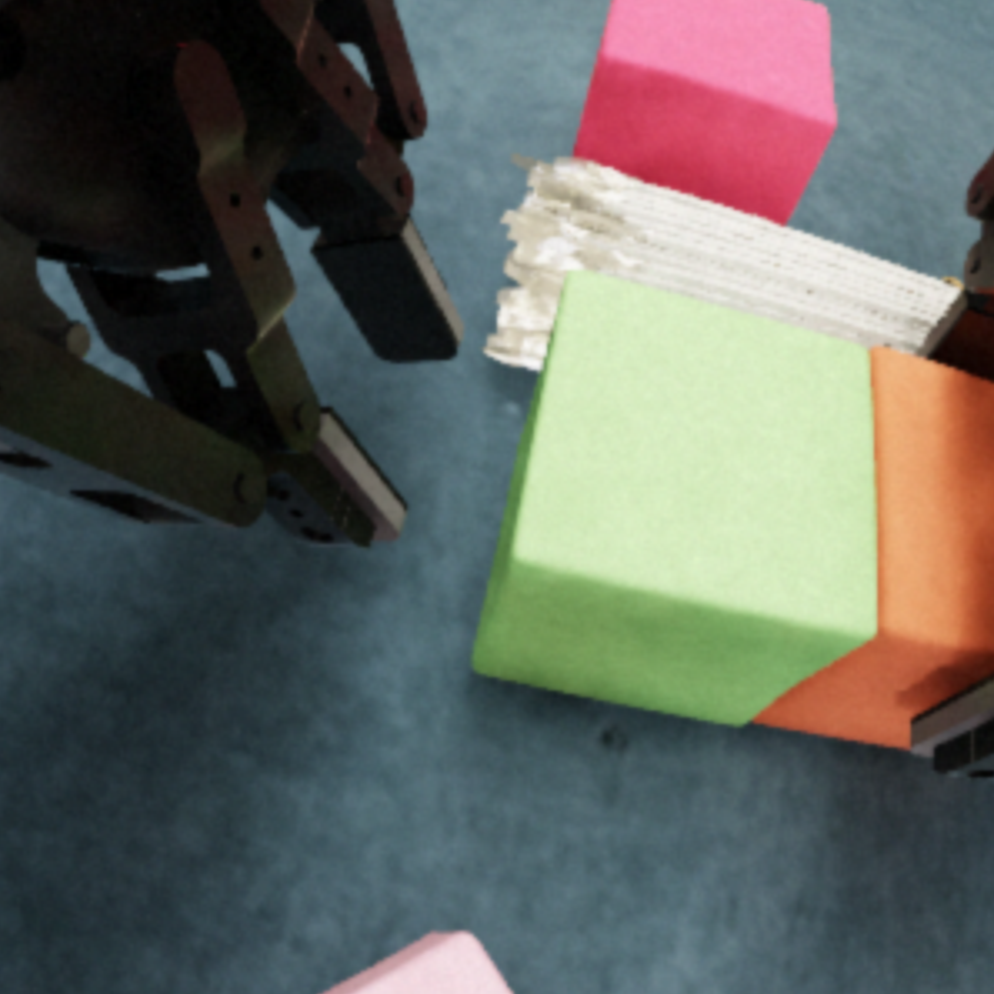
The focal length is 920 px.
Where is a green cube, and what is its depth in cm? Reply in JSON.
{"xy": [742, 465], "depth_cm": 17.2}
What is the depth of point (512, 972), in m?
0.18
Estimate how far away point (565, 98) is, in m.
0.33
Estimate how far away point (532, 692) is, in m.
0.22
